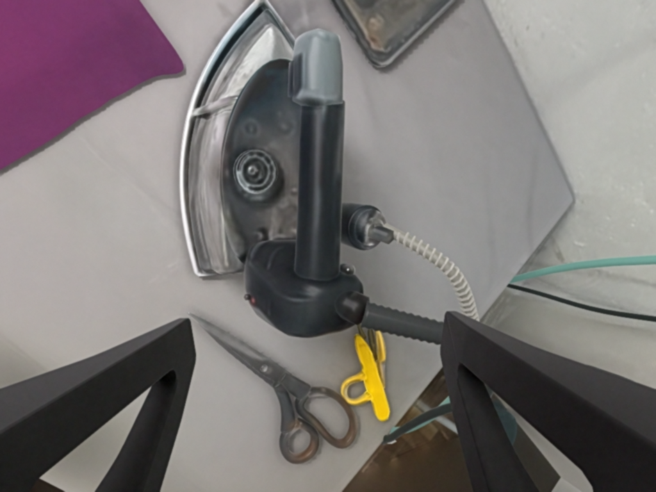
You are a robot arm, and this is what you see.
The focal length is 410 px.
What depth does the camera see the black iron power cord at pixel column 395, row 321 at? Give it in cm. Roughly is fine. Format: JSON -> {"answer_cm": 24}
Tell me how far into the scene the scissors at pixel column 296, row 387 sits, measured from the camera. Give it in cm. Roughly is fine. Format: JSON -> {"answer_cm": 40}
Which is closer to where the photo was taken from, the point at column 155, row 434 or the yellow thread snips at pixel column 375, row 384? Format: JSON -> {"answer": "point at column 155, row 434"}
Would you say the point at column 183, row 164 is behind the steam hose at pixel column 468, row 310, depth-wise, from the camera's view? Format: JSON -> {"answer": true}
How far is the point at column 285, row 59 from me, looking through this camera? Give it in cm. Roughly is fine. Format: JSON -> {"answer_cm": 29}
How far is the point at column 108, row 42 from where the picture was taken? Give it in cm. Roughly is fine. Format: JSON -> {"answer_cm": 29}
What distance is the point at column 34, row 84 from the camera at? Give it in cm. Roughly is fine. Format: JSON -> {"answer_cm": 28}
